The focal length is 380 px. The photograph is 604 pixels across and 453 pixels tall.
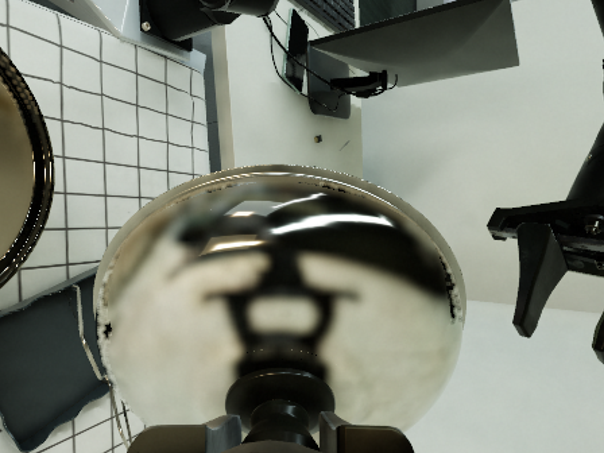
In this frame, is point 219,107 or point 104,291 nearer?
point 104,291

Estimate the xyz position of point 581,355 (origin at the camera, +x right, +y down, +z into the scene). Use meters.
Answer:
(0.683, 0.316, 0.940)

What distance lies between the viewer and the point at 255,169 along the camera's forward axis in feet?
0.568

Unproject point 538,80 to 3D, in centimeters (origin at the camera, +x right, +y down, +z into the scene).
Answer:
(79.5, -49.1, 133.2)

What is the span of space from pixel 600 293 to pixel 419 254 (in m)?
1.443

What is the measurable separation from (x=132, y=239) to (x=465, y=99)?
1517mm

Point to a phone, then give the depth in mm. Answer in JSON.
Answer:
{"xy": [293, 39], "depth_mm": 809}

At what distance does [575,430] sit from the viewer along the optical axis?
63.6cm

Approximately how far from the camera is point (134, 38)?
19.04 inches

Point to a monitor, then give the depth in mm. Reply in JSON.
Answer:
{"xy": [468, 43], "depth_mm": 712}

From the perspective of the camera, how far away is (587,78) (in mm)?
1267

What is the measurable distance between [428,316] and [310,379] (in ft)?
0.201

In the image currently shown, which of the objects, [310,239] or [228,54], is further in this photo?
[228,54]

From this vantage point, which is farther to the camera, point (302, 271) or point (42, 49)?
point (42, 49)

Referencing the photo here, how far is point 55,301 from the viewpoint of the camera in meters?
0.405

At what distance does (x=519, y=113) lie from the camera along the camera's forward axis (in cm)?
136.3

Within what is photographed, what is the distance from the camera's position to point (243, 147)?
685mm

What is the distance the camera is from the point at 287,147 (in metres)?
0.812

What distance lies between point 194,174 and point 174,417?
17.09 inches

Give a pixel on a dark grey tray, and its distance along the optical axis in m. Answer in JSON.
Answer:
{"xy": [43, 333], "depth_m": 0.394}
